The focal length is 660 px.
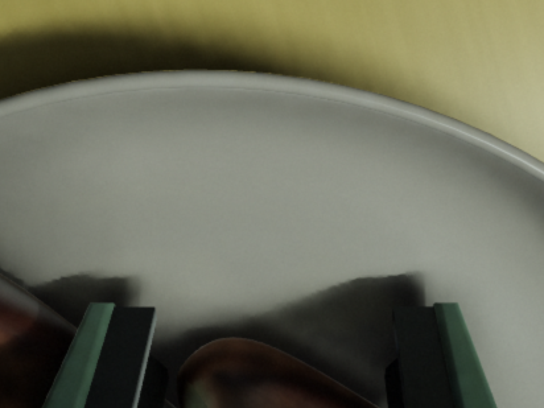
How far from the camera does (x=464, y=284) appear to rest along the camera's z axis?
130mm

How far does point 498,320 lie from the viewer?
13.1cm

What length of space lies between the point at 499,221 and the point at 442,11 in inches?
1.70

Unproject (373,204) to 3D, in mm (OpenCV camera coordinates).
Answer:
(19, 0, 125)

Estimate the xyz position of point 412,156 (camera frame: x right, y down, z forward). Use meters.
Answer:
(0.026, -0.009, 0.119)

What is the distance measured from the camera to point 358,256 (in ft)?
0.423

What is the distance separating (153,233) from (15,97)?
0.128 ft

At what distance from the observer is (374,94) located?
3.90 inches

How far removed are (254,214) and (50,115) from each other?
4.1 cm

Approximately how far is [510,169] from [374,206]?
27 millimetres

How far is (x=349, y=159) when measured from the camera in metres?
0.122

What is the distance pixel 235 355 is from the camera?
0.416 feet

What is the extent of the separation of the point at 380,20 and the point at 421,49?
0.034 ft

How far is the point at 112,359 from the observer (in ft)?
0.375

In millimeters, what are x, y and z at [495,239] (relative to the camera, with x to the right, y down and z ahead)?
(43, 7, 125)

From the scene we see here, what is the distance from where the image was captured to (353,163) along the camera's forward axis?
12.2cm

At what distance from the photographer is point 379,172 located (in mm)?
122

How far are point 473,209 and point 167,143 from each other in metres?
0.059
